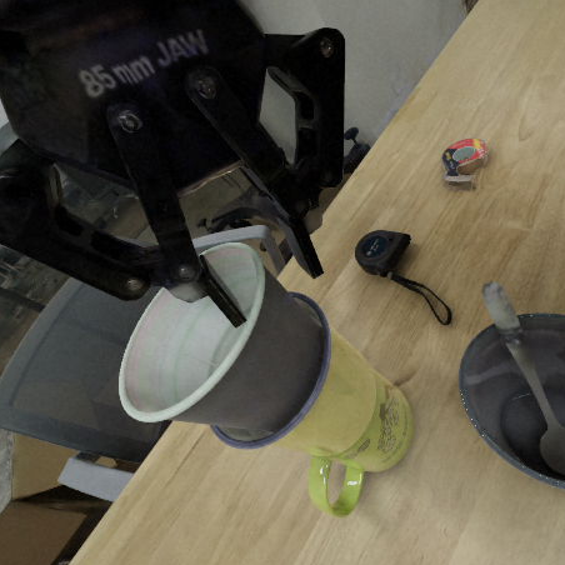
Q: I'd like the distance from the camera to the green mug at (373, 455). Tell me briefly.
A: The camera is 0.237 metres from the green mug at (373, 455).
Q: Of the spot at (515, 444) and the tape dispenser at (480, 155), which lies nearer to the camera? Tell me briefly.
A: It's the spot at (515, 444).
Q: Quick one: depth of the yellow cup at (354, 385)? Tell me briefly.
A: Maybe 0.189 metres.
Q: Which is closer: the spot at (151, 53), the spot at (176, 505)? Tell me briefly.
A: It's the spot at (151, 53).
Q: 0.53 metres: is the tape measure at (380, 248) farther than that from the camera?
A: Nope
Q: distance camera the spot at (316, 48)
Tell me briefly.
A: Maybe 0.102 metres.
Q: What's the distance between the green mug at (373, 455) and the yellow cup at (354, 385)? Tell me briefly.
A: About 0.091 metres apart.
